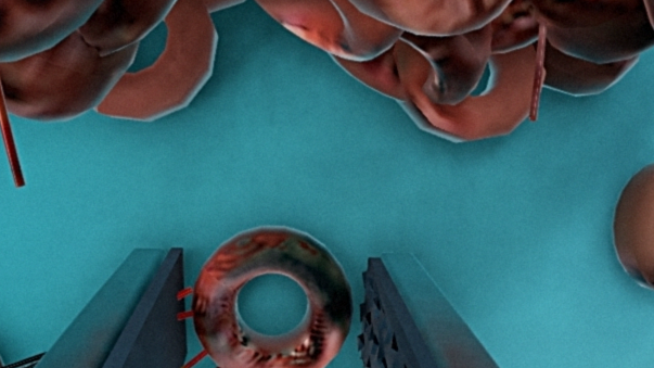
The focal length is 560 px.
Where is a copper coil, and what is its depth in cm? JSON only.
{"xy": [322, 324], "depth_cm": 8.9}
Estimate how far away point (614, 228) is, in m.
0.096
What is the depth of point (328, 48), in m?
0.076
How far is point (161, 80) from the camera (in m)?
0.083
